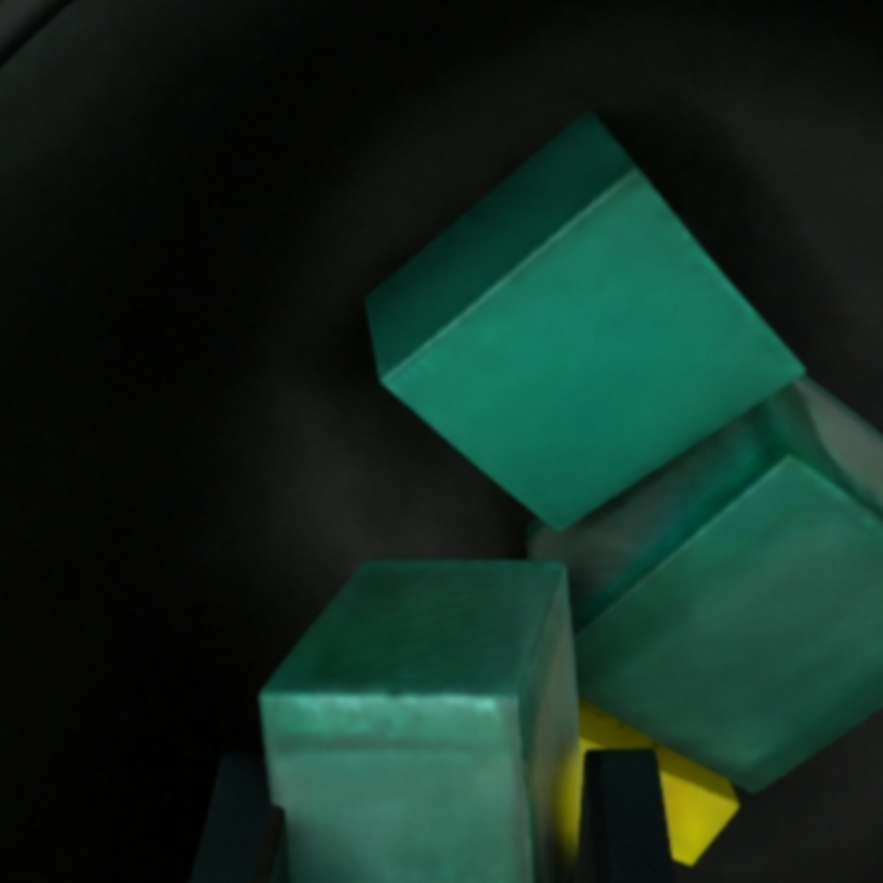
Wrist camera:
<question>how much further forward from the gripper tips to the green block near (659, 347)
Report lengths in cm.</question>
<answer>Looks like 2.9 centimeters.</answer>
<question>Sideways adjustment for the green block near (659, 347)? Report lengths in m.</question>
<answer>0.022 meters right, approximately.</answer>
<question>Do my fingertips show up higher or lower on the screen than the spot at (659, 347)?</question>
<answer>In the photo, the fingertips appear lower than the spot at (659, 347).</answer>
